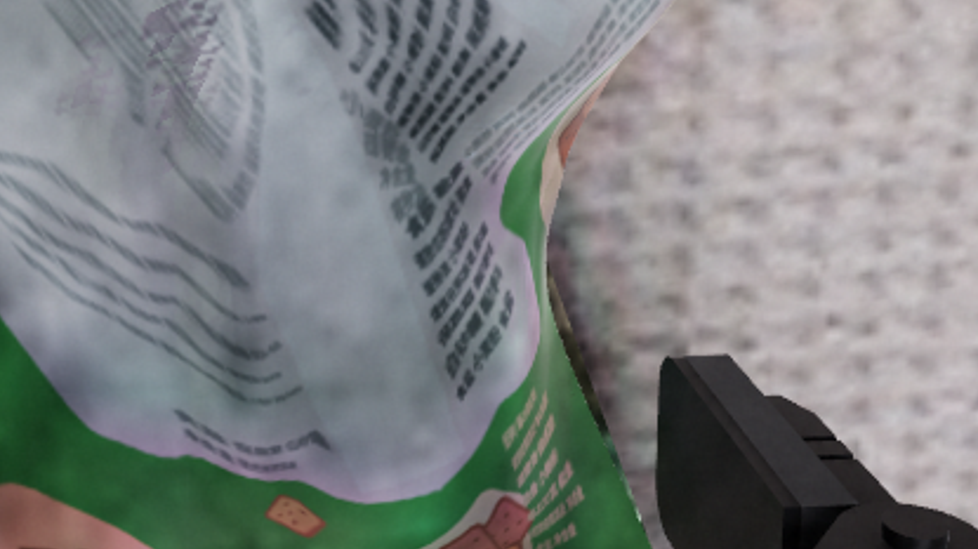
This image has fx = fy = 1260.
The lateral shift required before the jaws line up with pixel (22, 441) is 3.7cm to the left.
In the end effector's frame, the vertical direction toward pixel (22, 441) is down.
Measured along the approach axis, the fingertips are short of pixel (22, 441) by 1.9cm.
